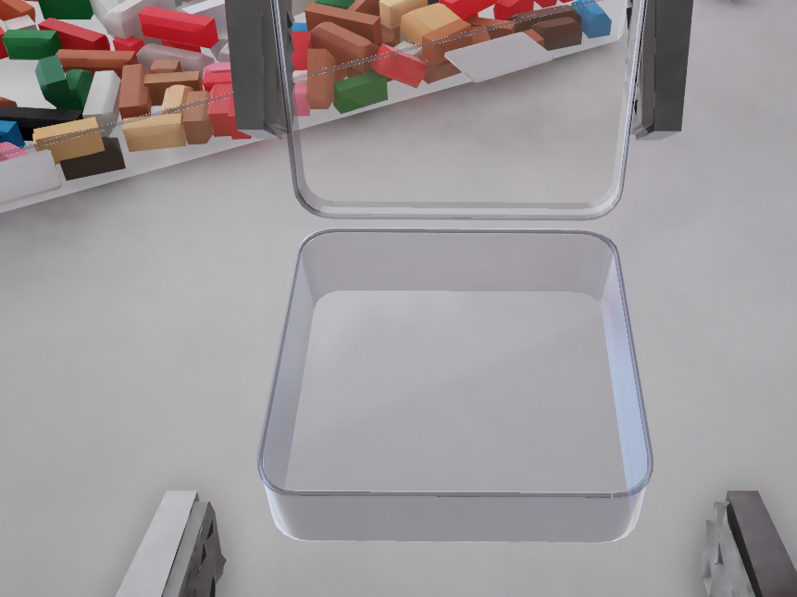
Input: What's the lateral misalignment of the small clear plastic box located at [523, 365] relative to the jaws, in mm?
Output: right 10
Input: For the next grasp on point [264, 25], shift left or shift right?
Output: left
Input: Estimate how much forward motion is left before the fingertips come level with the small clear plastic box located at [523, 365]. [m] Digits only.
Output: 0.031
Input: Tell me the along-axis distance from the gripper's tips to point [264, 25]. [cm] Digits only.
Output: 5.3
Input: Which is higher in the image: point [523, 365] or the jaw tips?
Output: point [523, 365]
